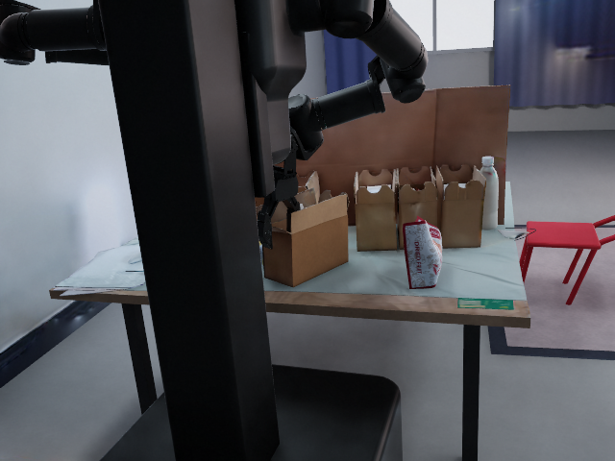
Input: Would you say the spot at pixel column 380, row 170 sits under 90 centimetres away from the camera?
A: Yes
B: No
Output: B
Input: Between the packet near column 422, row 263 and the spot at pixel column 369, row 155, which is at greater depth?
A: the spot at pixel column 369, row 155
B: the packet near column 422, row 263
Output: A
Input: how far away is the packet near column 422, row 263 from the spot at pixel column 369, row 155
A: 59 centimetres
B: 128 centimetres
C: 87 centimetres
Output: A
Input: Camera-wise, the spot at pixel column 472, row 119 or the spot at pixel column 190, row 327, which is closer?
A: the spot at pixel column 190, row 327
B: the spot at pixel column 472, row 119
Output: A
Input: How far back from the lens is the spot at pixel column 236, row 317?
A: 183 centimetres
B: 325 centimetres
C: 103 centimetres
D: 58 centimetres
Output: C
